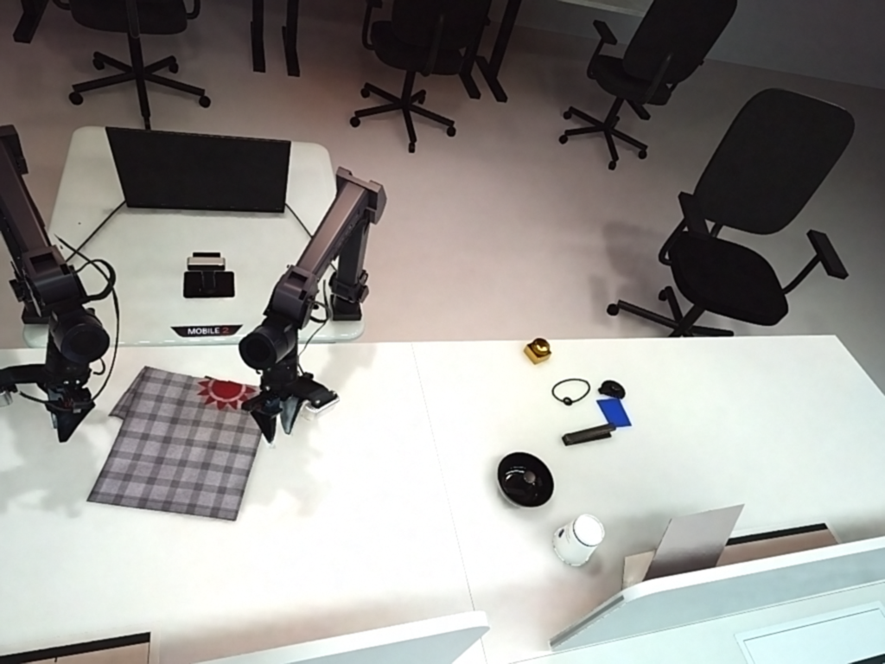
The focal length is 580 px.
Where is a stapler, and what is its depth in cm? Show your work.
Pixel: (597, 432)
Opposite edges: (562, 441), (616, 428)
Apparent span = √((616 − 562)² + (441 − 428)²) = 56 px
Actual span ≈ 13.0 cm
Distance = focal length × actual span / apparent span = 580 × 13.0 / 56 = 134.6 cm
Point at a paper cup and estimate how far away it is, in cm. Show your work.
Pixel: (569, 537)
Opposite edges: (559, 558), (597, 519)
Apparent span = √((597 − 559)² + (558 − 519)²) = 54 px
Actual span ≈ 10.9 cm
Distance = focal length × actual span / apparent span = 580 × 10.9 / 54 = 117.1 cm
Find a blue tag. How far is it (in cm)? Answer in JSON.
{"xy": [610, 405], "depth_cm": 139.9}
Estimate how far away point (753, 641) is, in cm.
110.2
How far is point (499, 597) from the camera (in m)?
1.039
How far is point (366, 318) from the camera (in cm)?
239.5
